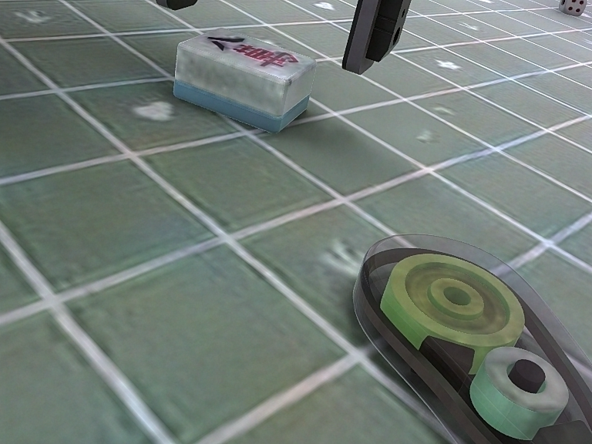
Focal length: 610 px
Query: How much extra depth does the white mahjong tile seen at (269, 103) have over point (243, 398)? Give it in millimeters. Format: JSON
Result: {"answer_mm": 95}
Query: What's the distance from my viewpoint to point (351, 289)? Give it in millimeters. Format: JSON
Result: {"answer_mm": 157}
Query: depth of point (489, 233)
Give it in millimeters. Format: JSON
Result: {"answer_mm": 195}
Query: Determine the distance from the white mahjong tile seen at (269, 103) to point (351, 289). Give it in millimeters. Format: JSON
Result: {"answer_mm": 87}
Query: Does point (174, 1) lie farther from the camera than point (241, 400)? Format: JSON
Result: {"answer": true}
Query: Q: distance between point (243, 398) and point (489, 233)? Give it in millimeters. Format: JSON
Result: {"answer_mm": 107}
